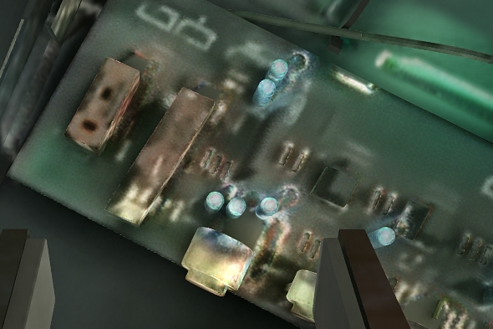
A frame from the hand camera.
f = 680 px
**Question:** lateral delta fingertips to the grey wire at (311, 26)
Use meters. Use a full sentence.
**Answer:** With respect to the gripper tips, the lateral displacement of the grey wire at (311, 26) is 0.042 meters right.

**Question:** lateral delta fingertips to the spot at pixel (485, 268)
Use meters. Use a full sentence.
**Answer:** With respect to the gripper tips, the lateral displacement of the spot at pixel (485, 268) is 0.095 meters right.

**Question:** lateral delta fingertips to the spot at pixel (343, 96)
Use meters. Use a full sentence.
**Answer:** With respect to the gripper tips, the lateral displacement of the spot at pixel (343, 96) is 0.052 meters right.

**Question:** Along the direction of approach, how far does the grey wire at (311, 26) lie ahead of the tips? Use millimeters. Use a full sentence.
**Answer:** Along the tool axis, the grey wire at (311, 26) sits beyond the tool tip by 123 millimeters.

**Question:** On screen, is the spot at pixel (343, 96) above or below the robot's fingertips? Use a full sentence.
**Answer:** In the camera image, the spot at pixel (343, 96) is above the robot's fingertips.

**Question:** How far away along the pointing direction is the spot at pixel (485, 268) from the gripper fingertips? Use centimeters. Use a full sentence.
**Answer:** The along-axis distance from the fingertips to the spot at pixel (485, 268) works out to 7.3 centimeters.

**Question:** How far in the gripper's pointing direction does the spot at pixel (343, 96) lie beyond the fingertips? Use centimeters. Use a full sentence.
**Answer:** The remaining forward travel before the fingers are even with the spot at pixel (343, 96) is 11.0 centimeters.

